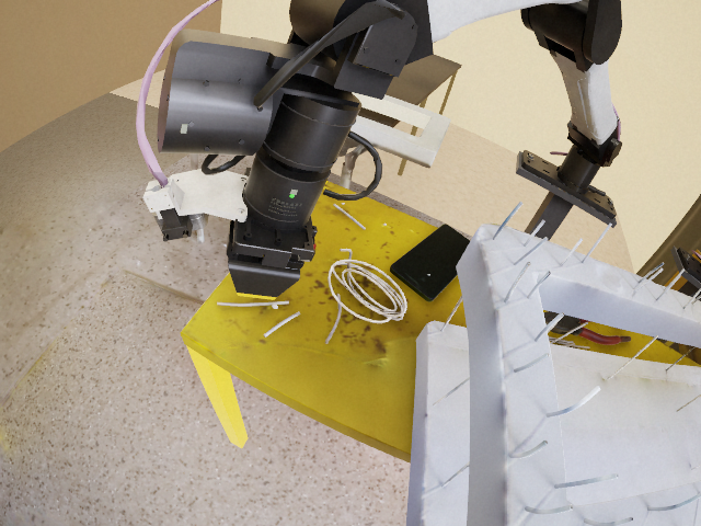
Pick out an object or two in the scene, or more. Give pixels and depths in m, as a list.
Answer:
- black phone (424, 275): 0.438 m
- coiled white wire (381, 283): 0.398 m
- red handled pliers (587, 332): 0.419 m

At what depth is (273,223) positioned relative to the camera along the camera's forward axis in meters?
0.25

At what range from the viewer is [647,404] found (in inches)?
12.61

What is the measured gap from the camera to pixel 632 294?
0.849ft

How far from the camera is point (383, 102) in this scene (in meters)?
0.87

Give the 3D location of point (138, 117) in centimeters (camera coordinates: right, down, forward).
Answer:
(-14.9, -10.2, 20.3)

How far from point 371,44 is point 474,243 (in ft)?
0.55

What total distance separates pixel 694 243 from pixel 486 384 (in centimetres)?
135.4

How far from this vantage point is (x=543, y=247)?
272 mm

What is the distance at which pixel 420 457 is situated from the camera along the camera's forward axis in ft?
0.88

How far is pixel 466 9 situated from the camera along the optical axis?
18.0 centimetres

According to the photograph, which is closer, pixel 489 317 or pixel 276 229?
pixel 489 317

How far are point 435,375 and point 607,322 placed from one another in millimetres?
181

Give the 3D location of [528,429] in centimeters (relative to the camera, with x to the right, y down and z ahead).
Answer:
(9.6, 9.0, 16.0)

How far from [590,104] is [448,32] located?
0.940 feet

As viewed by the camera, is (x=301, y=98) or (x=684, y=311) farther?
(x=684, y=311)

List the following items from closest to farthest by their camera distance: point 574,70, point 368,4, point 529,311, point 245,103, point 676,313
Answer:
point 368,4, point 245,103, point 529,311, point 676,313, point 574,70

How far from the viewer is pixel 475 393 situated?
0.20 meters
